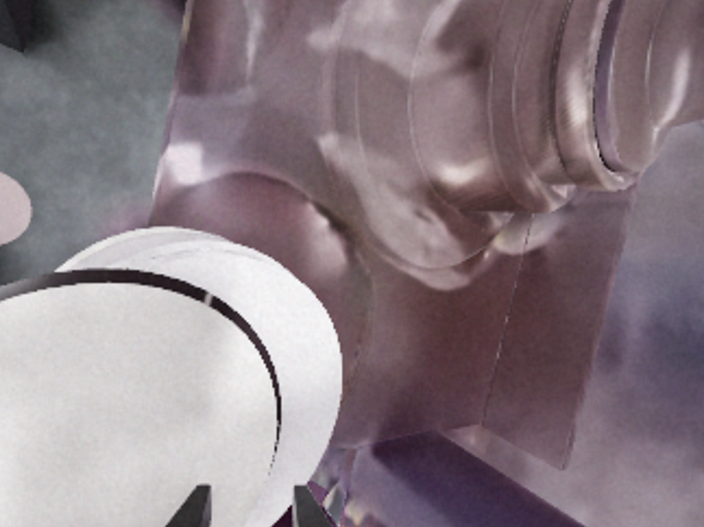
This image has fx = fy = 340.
Order the plain white lid at pixel (x=297, y=345) and the point at (x=92, y=408) by distance to the camera: which is closest? Reply in plain English. -> Going with the point at (x=92, y=408).
Along the viewing direction, how far away is the point at (x=88, y=473) (inches)? Reply in plain English. -> 3.6 inches or so.
How far from the plain white lid at pixel (x=297, y=345) is the point at (x=92, y=408) (inches)? Reply in plain English. -> About 3.2 inches apart.
farther from camera: the point at (x=676, y=107) than the point at (x=51, y=377)? -> Yes.
